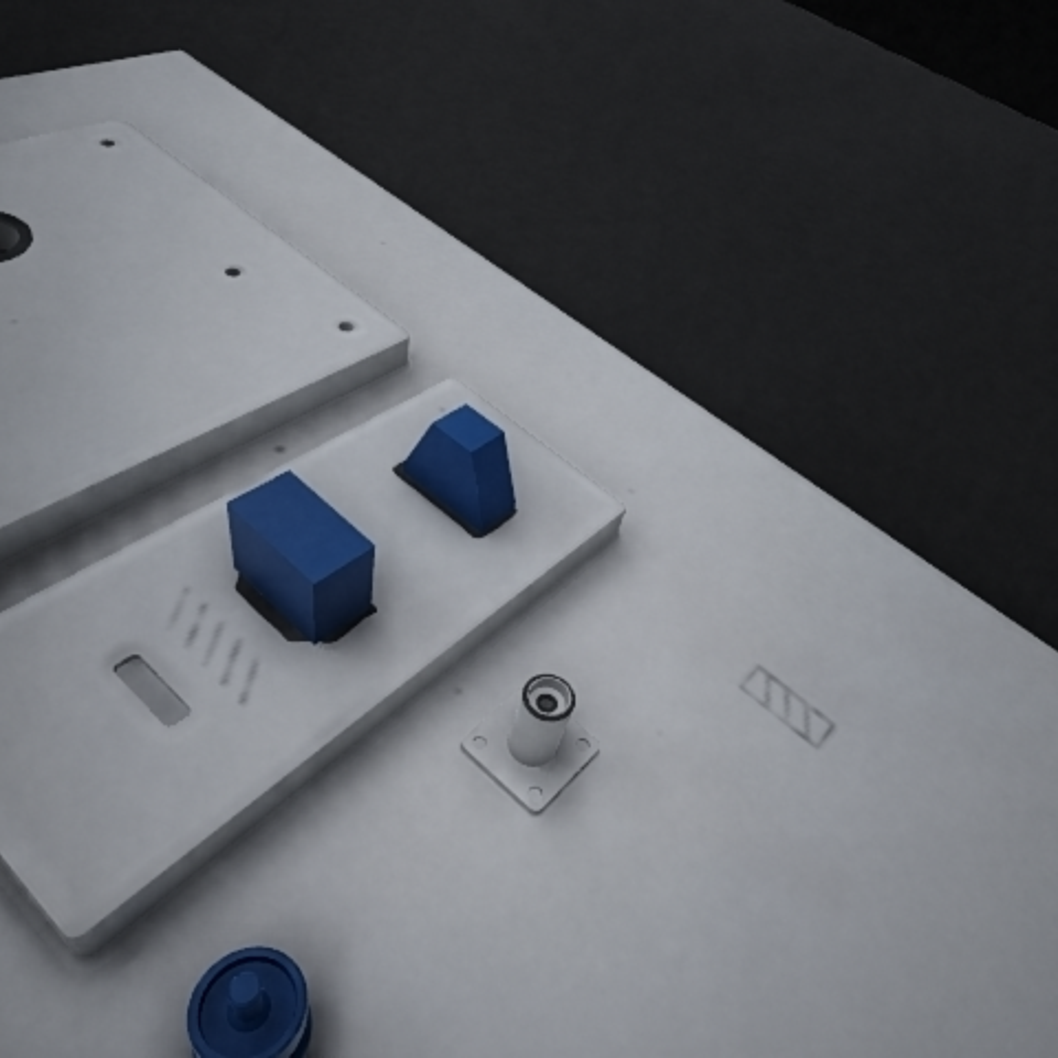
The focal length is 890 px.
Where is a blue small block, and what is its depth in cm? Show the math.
Position in the image: (457, 468)
Edges: (425, 429), (515, 500)
Size in pixels = sqrt((515 - 425)**2 + (500 - 429)**2) = 115 px
True size ~ 2.2 cm
Depth = focal length * true size / size in pixels = 890 * 2.2 / 115 = 17.0 cm
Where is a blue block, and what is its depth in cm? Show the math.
Position in the image: (300, 549)
Edges: (241, 494), (361, 613)
Size in pixels = sqrt((361 - 241)**2 + (613 - 494)**2) = 169 px
True size ~ 2.7 cm
Depth = focal length * true size / size in pixels = 890 * 2.7 / 169 = 14.2 cm
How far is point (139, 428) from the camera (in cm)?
16.7
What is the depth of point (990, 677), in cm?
18.5
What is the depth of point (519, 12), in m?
0.392
